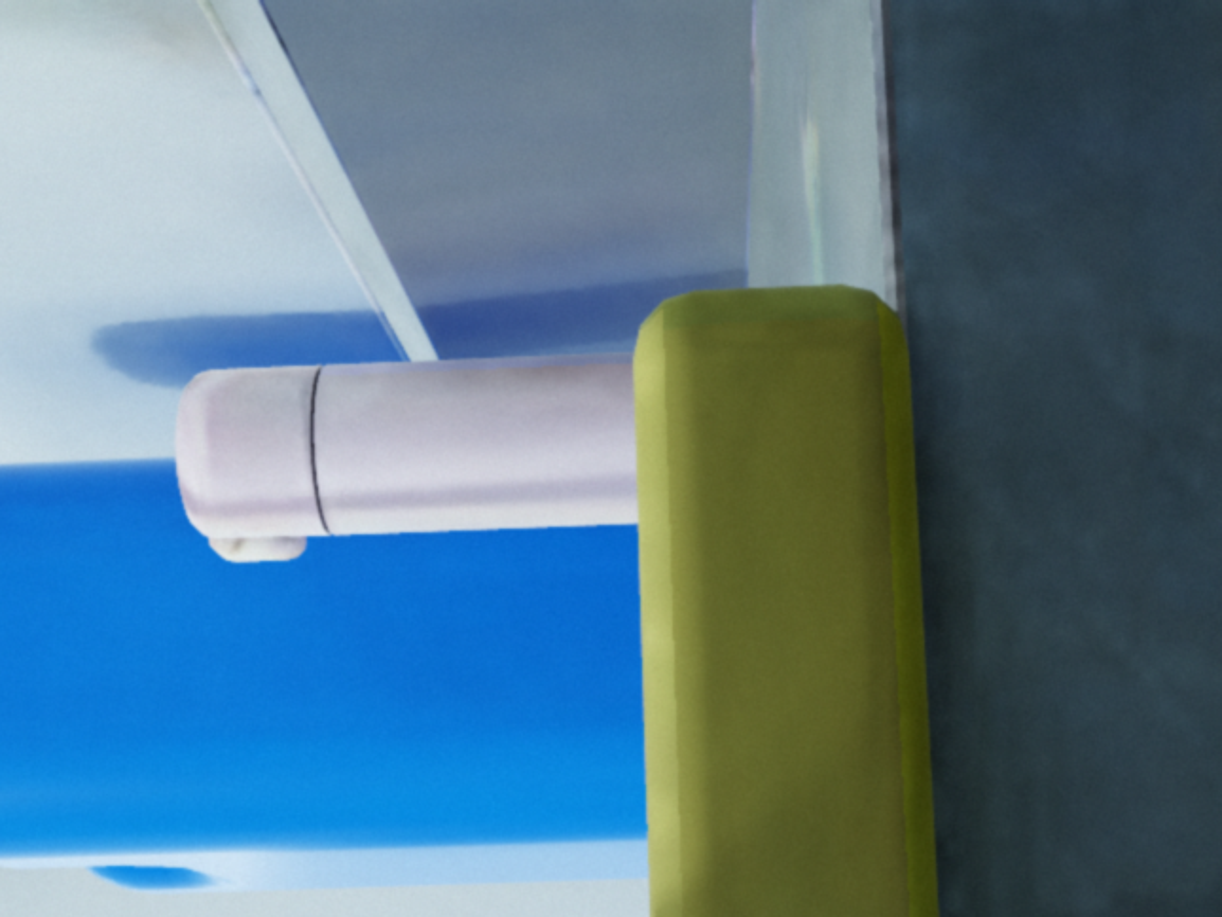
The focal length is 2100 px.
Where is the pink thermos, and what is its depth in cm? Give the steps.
Pixel: (421, 465)
Endpoints: (470, 358), (477, 530)
Size in pixels = √((477 − 470)² + (530 − 358)²) = 172 px
Physical size ≈ 6.0 cm
Distance = focal length × physical size ÷ size in pixels = 2100 × 6.0 ÷ 172 = 73.3 cm
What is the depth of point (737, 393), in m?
0.16
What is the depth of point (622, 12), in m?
0.53
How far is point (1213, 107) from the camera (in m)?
0.19
